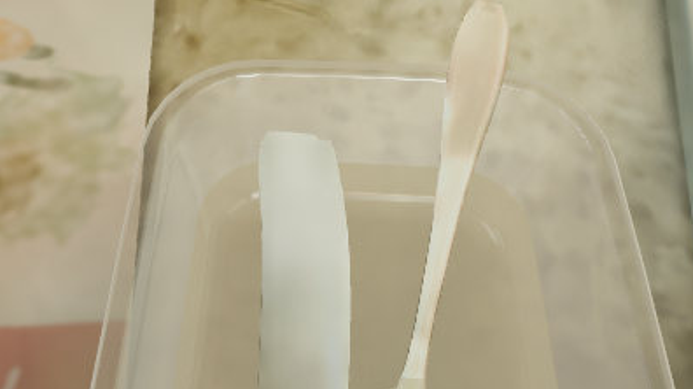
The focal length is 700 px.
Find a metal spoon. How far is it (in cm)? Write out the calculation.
Pixel: (471, 91)
Edges: (408, 378), (491, 0)
Span in the image = sqrt((491 - 408)^2 + (378 - 0)^2) = 387 px
Actual span: about 9.0 cm
Distance = focal length * actual span / span in the image = 700 * 9.0 / 387 = 16.3 cm
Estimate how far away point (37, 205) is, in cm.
20.5
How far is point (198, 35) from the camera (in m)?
0.244
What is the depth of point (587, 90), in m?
0.233
